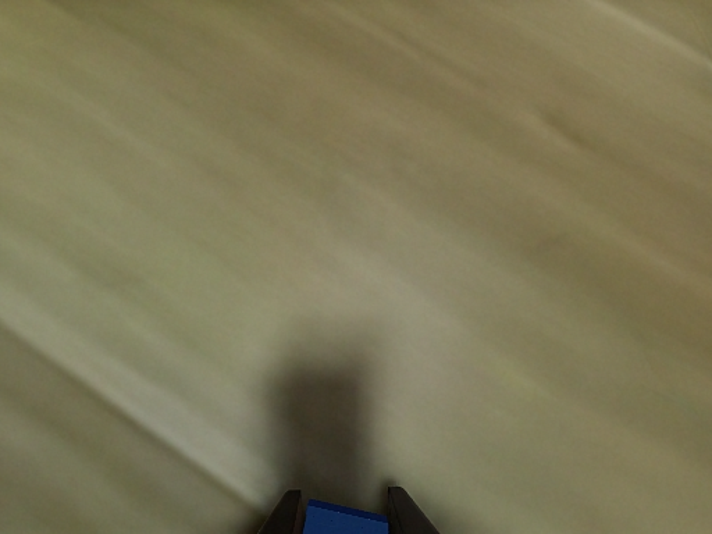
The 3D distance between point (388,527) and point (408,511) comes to 0.6 inches.
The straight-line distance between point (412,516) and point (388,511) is 0.6 inches.
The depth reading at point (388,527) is 3.8 inches.
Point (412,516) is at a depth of 3.3 inches.
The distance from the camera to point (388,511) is 3.8 inches.
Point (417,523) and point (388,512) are 0.7 inches apart.
